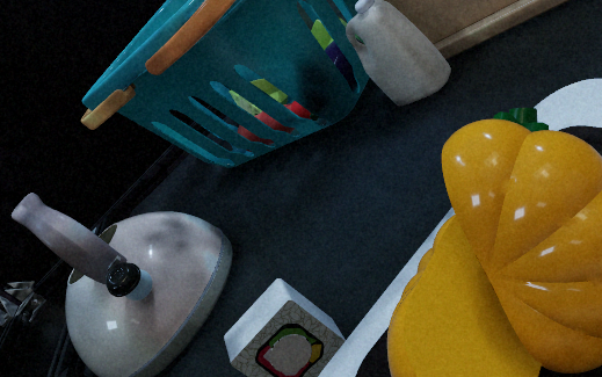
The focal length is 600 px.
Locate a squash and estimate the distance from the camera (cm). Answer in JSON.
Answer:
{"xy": [538, 230], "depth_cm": 11.2}

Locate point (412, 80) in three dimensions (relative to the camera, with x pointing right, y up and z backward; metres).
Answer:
(0.065, 0.063, -0.347)

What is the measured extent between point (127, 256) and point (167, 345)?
6.0cm

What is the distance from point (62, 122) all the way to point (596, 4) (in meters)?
0.59

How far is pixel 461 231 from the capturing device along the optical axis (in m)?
0.14

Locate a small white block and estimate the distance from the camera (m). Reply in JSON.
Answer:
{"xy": [295, 357], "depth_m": 0.250}

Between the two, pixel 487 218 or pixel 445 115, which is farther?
pixel 445 115

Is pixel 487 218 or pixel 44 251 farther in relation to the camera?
pixel 44 251

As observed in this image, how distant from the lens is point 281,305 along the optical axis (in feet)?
0.80

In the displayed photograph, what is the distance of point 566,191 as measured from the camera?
0.11 metres

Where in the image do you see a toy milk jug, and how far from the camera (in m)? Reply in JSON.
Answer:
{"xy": [398, 40], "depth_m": 0.332}

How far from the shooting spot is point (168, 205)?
625 mm

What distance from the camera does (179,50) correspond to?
0.36 metres

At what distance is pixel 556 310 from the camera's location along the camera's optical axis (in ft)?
0.38

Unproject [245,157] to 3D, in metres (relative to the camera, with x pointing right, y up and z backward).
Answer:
(-0.046, 0.026, -0.502)

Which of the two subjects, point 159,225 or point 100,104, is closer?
point 159,225

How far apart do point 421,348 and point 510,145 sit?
4.5cm

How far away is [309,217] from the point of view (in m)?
0.37

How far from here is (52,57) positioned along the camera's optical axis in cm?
67.0

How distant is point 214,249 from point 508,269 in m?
0.29
